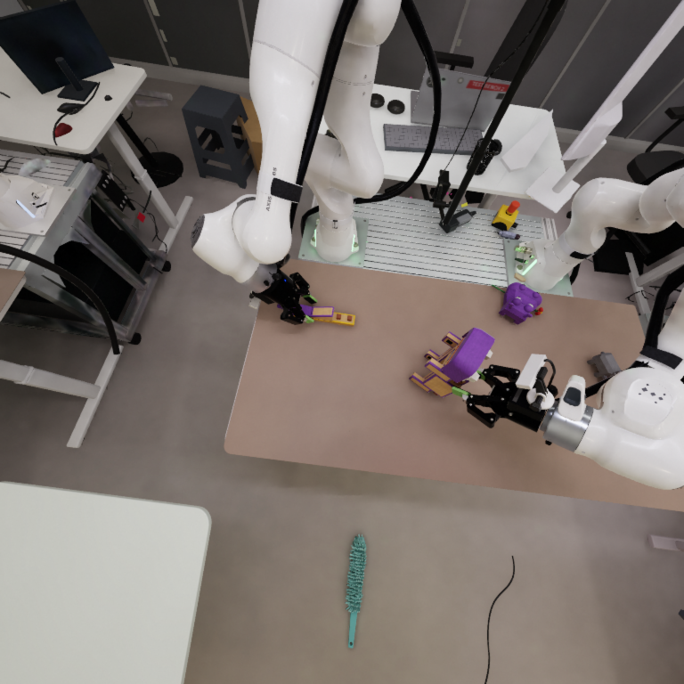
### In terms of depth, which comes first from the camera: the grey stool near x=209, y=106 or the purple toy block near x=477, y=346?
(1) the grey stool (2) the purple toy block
2

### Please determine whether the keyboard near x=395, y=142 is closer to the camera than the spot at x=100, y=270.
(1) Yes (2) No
1

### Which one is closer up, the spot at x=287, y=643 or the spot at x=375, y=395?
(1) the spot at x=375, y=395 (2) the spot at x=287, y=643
1

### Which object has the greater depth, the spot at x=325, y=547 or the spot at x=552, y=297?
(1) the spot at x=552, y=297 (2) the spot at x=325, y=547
2

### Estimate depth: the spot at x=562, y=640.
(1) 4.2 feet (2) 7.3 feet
1

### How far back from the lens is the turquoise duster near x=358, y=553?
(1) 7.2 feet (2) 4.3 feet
2

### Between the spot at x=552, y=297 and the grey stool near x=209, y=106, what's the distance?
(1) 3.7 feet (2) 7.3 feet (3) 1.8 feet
2

